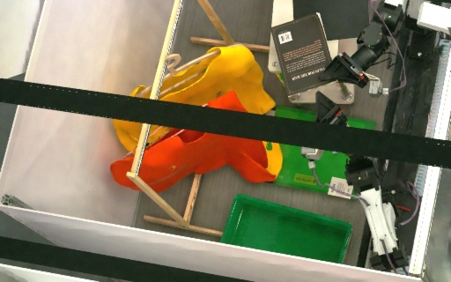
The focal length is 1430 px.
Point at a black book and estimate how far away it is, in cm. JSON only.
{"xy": [298, 70], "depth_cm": 399.6}
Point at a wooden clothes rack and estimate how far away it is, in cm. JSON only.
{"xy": [136, 161], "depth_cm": 385.4}
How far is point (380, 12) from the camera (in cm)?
394.2
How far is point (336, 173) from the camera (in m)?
4.326
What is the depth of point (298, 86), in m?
3.985
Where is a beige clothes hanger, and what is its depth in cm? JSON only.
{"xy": [170, 68], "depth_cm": 401.0}
